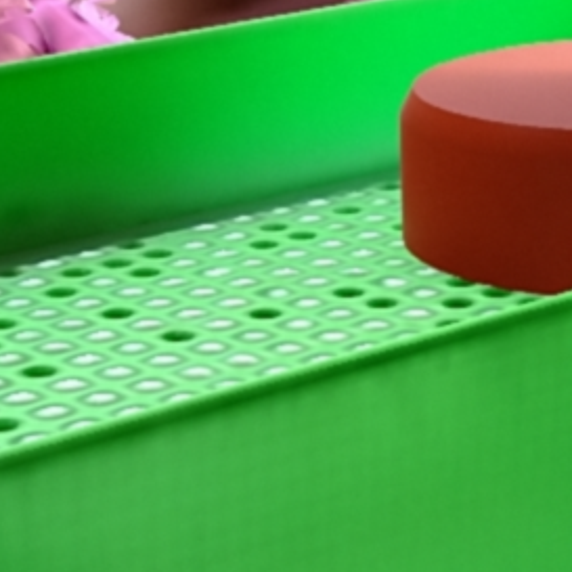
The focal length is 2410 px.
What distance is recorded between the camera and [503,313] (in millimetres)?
216

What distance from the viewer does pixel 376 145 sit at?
39.1 cm

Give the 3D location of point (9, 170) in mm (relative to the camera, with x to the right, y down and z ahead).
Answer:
(-40, -17, 350)

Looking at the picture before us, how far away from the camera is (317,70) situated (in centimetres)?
38.2

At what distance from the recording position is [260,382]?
0.655ft

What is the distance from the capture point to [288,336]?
30.7cm

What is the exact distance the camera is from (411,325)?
12.17 inches

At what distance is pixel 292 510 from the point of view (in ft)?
0.672

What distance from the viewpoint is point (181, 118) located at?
1.204 ft

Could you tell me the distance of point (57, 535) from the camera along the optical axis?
0.622ft

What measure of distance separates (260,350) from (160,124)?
0.073 meters

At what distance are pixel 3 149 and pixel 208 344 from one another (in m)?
0.061

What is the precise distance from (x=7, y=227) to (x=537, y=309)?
0.484 ft

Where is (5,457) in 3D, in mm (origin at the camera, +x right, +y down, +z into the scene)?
(-22, 13, 185)

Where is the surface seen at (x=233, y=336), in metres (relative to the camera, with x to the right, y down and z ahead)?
(-0.007, 0.006, 0.308)

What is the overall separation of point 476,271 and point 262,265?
0.032m

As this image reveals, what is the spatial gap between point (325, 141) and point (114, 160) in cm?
4.0
